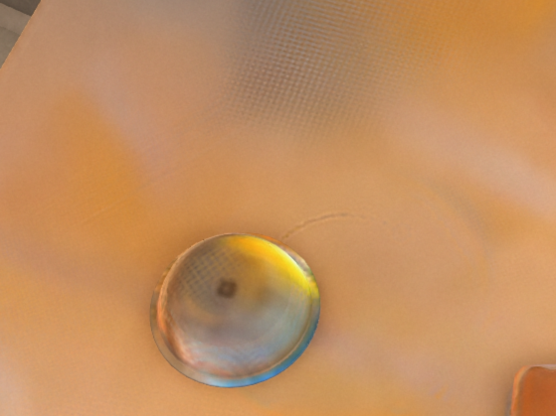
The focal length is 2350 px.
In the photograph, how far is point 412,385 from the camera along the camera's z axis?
76.4 centimetres

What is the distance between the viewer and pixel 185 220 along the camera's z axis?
80.3 cm

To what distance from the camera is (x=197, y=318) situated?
2.504 ft

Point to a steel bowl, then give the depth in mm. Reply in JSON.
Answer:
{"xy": [219, 339], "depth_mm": 762}

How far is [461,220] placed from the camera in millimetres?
790

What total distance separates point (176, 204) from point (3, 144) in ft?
0.224

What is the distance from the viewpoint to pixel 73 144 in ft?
2.701

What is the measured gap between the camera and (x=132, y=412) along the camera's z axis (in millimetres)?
772

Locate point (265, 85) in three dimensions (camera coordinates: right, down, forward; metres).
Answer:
(-0.005, -0.043, 0.825)

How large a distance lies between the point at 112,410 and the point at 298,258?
0.265ft

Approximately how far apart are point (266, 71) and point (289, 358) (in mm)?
113

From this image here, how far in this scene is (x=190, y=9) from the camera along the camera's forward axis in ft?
2.770

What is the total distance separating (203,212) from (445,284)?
3.46 inches

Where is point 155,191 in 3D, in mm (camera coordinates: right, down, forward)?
(-42, -6, 810)

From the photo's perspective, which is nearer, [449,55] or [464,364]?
[464,364]

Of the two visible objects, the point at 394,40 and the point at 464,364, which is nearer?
the point at 464,364

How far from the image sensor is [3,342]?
2.591 ft
